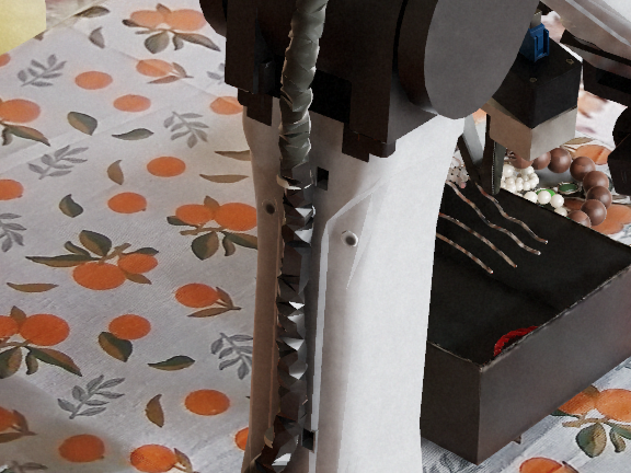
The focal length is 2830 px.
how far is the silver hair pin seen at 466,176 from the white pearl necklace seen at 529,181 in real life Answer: 0.15 metres
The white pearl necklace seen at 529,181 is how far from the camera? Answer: 1.54 metres
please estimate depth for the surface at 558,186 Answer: 1.55 metres
